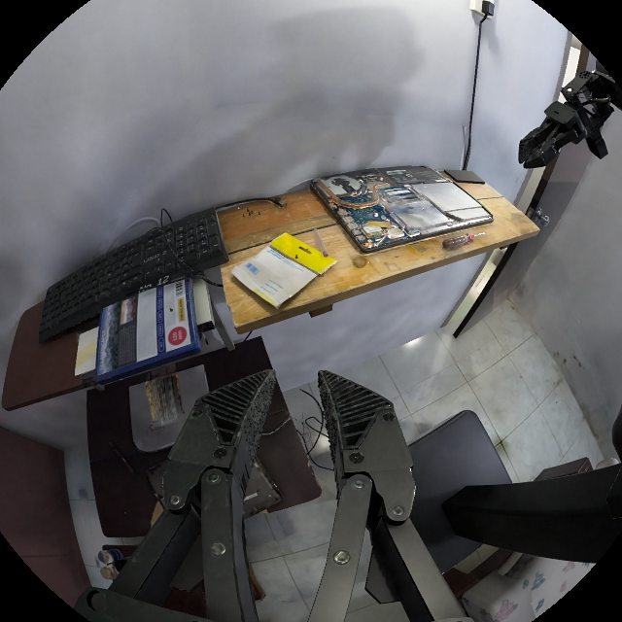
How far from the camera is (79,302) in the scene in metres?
0.342

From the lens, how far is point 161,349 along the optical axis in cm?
29.9

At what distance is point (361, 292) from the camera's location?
1.181 ft

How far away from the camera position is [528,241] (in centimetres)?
98.1

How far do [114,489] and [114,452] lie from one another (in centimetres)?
11.7

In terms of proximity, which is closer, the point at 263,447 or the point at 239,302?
the point at 239,302

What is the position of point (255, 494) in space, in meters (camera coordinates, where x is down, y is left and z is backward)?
(0.445, 0.136, -0.521)

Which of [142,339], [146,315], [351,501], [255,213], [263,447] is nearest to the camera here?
[351,501]

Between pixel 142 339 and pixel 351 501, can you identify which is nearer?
pixel 351 501

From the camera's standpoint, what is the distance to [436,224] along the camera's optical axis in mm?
406

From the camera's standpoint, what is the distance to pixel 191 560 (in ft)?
0.164

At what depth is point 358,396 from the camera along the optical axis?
0.115m

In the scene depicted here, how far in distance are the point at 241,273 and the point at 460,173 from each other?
63.4 cm

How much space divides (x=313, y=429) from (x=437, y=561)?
0.886 m

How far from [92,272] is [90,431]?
23.21 inches

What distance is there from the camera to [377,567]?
5.1 centimetres

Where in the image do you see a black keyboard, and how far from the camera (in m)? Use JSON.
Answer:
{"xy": [86, 283], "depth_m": 0.360}

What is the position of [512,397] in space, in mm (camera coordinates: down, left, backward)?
(563, -1305, -1284)

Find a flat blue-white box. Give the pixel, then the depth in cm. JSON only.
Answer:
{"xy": [145, 322], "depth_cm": 32.2}

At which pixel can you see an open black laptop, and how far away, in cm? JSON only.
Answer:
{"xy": [367, 190], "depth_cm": 46.3}
